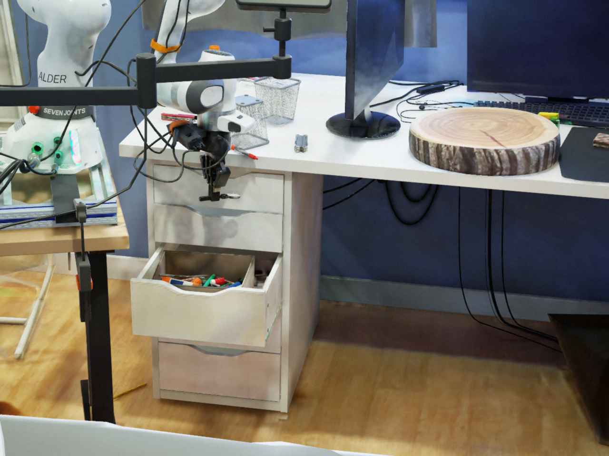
Input: how far is the wood slice seen at (x=505, y=131) from the gray mesh pen holder seen at (x=279, y=119) in real life
Output: 1.9 feet.
Input: From where this photo was taken, how far away is the wood slice seen at (x=505, y=131)?
Output: 9.6 feet.
Input: The open drawer seen at (x=171, y=309) or point (x=412, y=398), which one's closer?
Output: The open drawer seen at (x=171, y=309).
Input: In the actual world, point (x=330, y=92) is how far from the open drawer seen at (x=171, y=309)?
Output: 2.9 feet.
Input: So how far away from us is point (x=164, y=33) in this picture?
Output: 8.9 feet.
